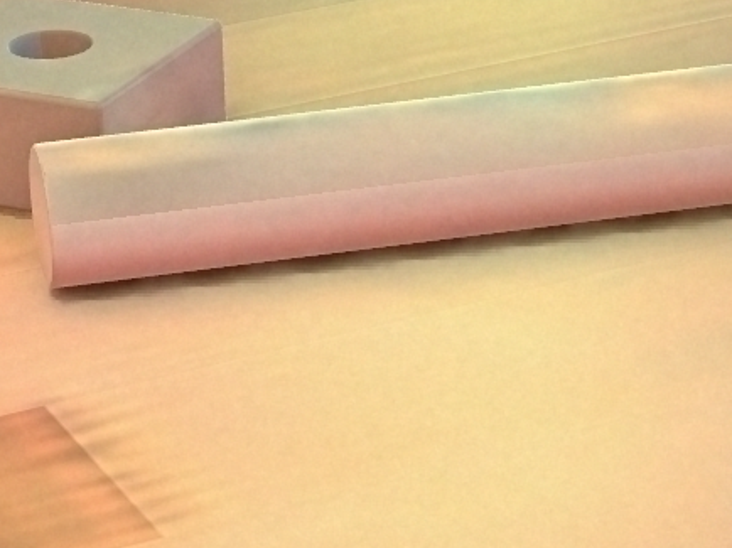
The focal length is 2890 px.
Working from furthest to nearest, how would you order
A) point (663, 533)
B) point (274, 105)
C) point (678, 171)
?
point (274, 105)
point (678, 171)
point (663, 533)

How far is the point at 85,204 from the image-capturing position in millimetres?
293

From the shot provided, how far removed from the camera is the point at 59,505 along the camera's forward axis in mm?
259

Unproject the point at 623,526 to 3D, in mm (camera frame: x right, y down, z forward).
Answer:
(23, 22, 254)

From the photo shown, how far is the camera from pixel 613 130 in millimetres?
305

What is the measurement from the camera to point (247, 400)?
27.8 centimetres

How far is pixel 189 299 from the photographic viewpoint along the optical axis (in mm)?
299

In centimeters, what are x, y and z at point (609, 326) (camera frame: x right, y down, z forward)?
(2.4, 0.5, 29.1)

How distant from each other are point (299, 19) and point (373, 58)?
0.059ft

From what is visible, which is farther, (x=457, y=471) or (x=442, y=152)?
(x=442, y=152)

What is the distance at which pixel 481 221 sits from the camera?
30.5 centimetres

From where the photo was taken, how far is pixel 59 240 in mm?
292

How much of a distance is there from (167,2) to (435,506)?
0.468 feet

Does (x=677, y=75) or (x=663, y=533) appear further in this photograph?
(x=677, y=75)

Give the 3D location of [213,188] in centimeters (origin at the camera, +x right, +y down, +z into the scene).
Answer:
(-1.6, -0.9, 29.5)

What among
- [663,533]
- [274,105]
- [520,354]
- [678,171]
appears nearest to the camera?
[663,533]

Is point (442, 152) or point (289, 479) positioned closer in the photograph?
point (289, 479)

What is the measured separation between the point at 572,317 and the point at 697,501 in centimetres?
3.9

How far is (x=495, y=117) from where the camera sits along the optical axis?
0.304 metres

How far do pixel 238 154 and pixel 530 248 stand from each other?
34 mm

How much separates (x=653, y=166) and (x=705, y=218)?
0.012 metres

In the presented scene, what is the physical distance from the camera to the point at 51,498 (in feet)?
0.855

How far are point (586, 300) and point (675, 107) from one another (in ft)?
0.083
